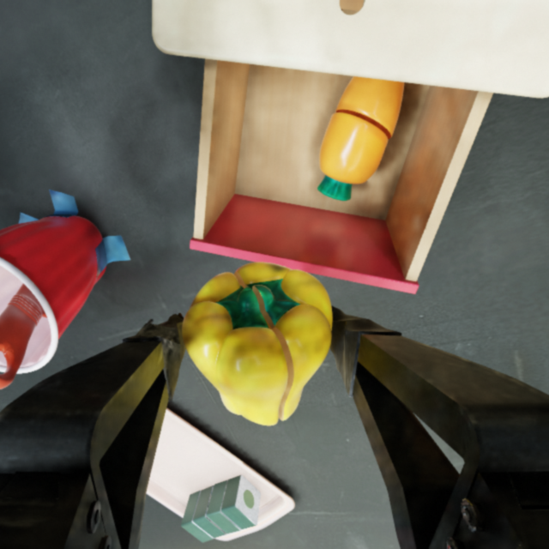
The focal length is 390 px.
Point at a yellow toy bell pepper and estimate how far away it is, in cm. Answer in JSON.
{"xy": [216, 331], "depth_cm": 12.3}
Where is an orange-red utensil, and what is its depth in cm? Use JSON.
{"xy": [17, 325], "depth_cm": 21.3}
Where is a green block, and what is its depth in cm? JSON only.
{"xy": [221, 521], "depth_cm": 43.3}
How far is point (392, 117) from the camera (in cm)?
20.6
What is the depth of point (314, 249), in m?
0.21
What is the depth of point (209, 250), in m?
0.21
